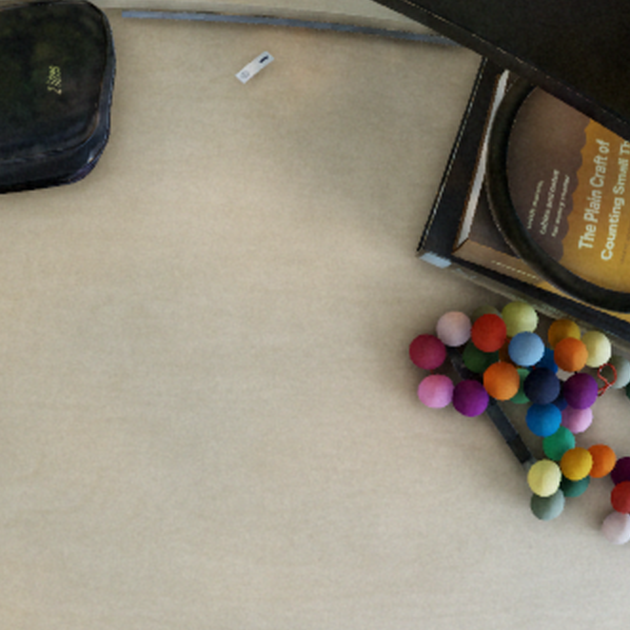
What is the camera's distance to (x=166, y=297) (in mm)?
542

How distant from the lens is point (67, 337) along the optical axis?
53.0 centimetres

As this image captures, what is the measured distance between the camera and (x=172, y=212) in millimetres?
551

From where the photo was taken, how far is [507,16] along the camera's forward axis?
0.38 metres

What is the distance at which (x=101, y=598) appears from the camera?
1.655ft

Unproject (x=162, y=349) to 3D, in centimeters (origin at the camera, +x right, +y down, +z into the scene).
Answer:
(-11.4, 2.6, 53.6)

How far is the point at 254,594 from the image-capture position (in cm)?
51.7

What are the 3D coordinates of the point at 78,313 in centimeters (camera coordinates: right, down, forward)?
(-18.0, -0.2, 53.3)

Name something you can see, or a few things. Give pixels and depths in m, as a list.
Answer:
- black book (436, 225): 0.541 m

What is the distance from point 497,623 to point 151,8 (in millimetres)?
582

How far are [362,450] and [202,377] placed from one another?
0.433 ft

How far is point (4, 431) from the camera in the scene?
0.52 metres

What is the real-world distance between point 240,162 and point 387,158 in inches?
4.62

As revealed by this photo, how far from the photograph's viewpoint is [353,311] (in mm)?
555

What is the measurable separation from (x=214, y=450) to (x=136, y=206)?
197 millimetres
